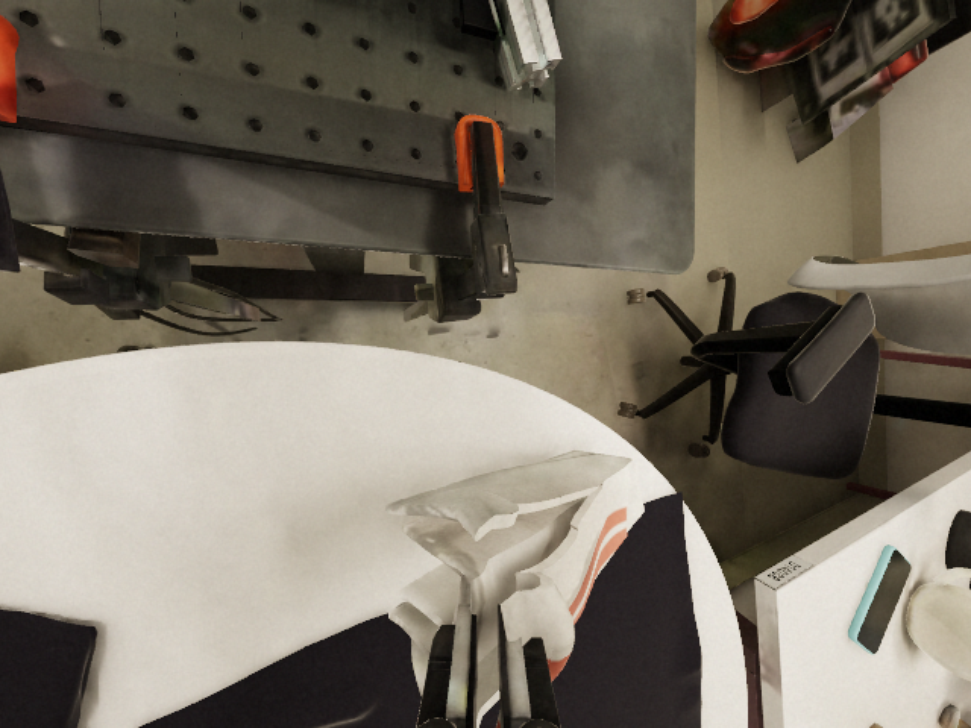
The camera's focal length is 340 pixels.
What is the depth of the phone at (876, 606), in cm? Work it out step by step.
Actual size: about 14.1 cm
Endpoints: (860, 646), (899, 551)
Apparent size = sqrt((899 - 860)^2 + (646 - 551)^2) = 103 px
Depth = focal length * actual size / apparent size = 340 * 14.1 / 103 = 46.5 cm
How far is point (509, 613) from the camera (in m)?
0.100
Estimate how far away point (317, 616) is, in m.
0.228
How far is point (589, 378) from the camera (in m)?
1.187
